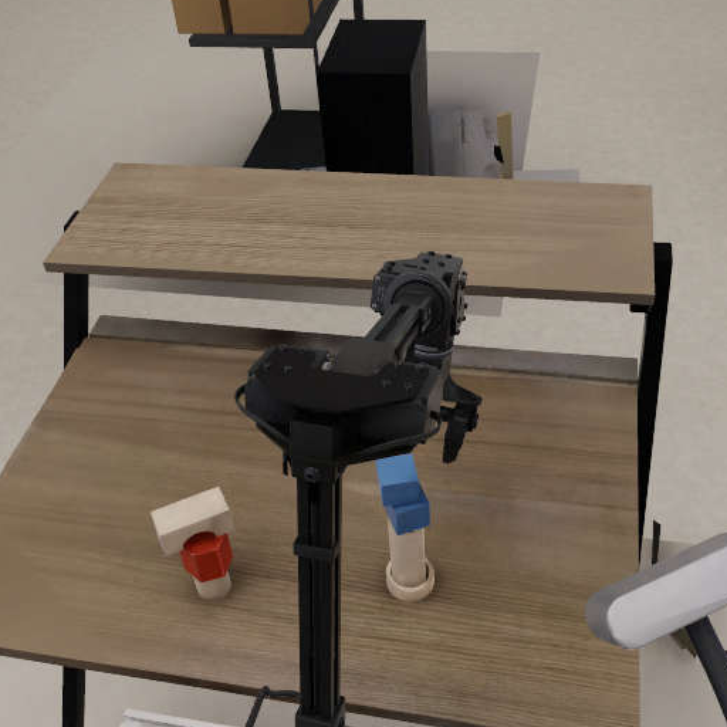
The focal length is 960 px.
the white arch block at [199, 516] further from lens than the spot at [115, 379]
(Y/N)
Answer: N
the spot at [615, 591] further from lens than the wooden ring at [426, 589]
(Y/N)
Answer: N
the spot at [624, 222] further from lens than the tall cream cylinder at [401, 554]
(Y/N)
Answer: Y
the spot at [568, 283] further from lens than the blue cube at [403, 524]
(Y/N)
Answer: Y
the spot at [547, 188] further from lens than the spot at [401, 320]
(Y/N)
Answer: Y
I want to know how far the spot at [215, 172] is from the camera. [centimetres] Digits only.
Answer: 116.6
